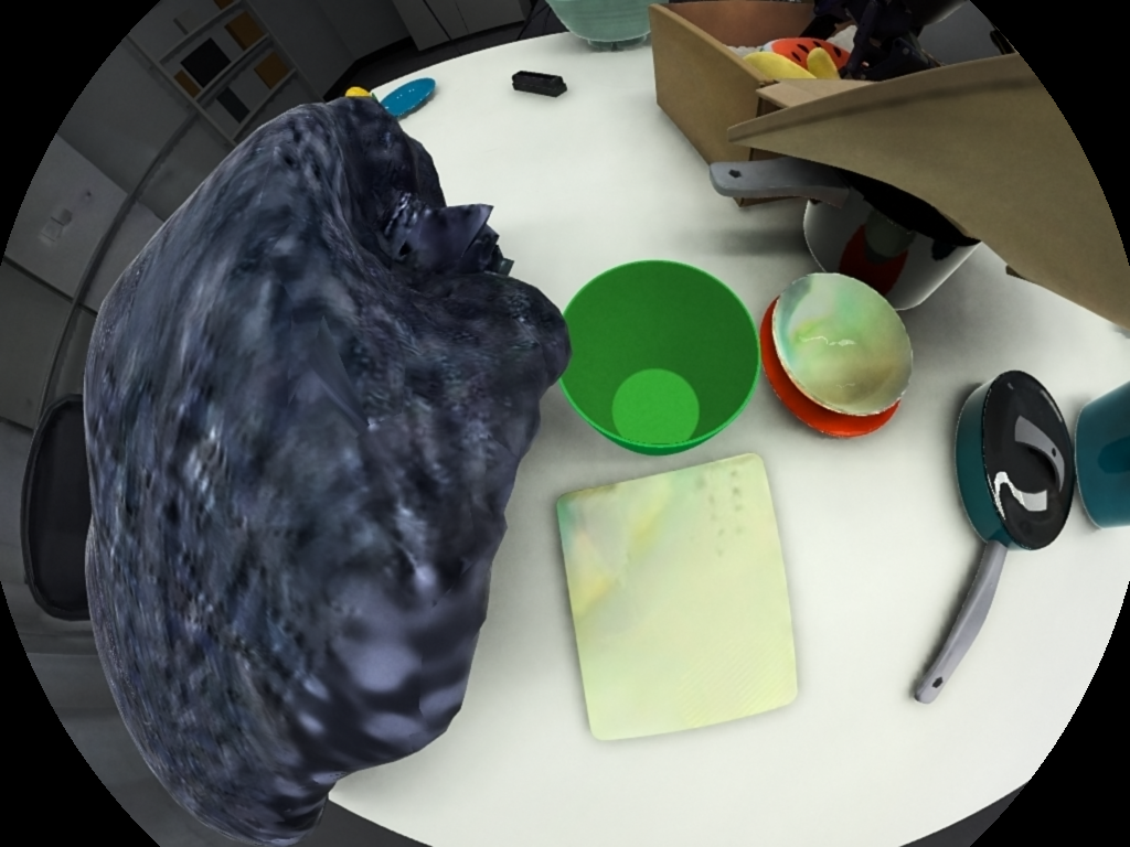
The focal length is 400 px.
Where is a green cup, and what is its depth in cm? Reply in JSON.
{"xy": [670, 336], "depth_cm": 19.4}
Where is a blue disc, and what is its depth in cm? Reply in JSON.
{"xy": [396, 105], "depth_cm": 40.2}
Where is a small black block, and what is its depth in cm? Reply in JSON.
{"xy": [541, 82], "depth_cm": 31.8}
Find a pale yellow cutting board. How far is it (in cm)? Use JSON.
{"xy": [672, 574], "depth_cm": 18.5}
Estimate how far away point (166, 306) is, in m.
0.07
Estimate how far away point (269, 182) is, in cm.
7.0
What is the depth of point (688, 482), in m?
0.20
